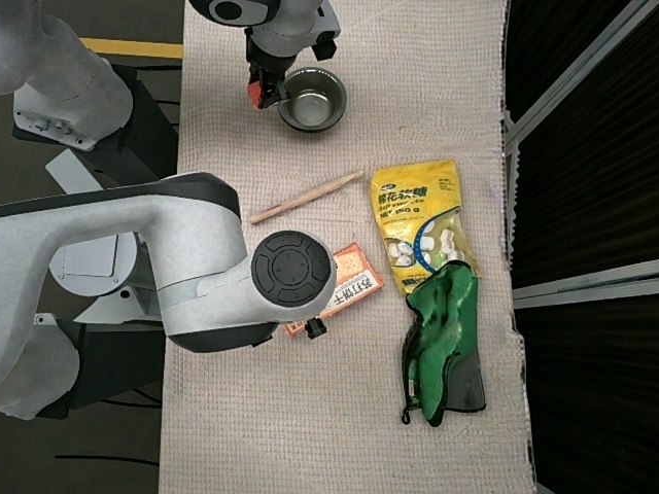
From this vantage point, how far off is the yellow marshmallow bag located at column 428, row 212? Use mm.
955 millimetres or so.
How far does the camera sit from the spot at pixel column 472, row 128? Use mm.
The spot at pixel column 472, row 128 sits about 1037 millimetres away.
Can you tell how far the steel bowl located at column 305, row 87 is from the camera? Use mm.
1020 millimetres from the camera.
